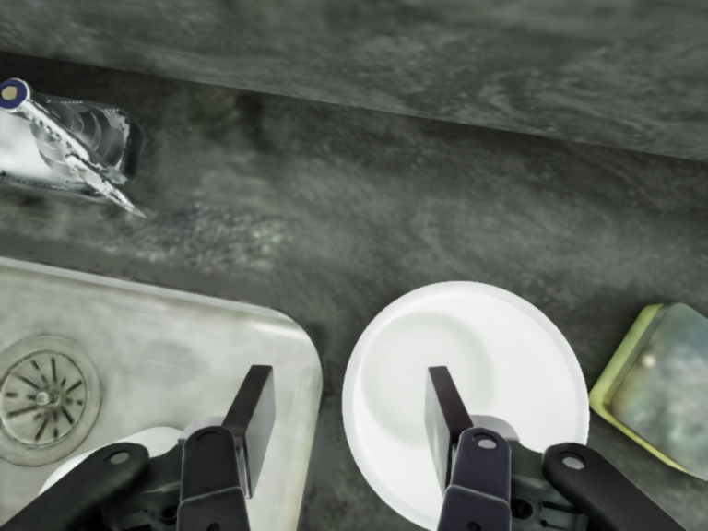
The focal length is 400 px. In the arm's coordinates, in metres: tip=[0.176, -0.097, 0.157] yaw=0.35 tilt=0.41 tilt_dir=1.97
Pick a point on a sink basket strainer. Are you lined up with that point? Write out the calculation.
Sink basket strainer: pixel (52, 405)
Spot straight below the gripper: (354, 370)
Gap right in the image ≈ -0.288 m
Gap up in the image ≈ -0.048 m
Image right, in the arm's axes = (cos(yaw), sin(yaw)) = (cos(0.35), sin(0.35)) = (0.939, 0.343)
Image up, in the arm's axes = (-sin(yaw), cos(yaw)) = (-0.343, 0.939)
Move = gap right × image right + gap up × image up = -0.288 × (0.939, 0.343) + (-0.048) × (-0.343, 0.939) = (-0.254, -0.144) m
New position = tip + move = (0.176, -0.097) + (-0.254, -0.144) = (-0.078, -0.241) m
Distance to move = √((-0.254)² + (-0.144)²) = 0.292 m
Lined up (within 0.02 m)? 0.292 ≥ 0.02, so no
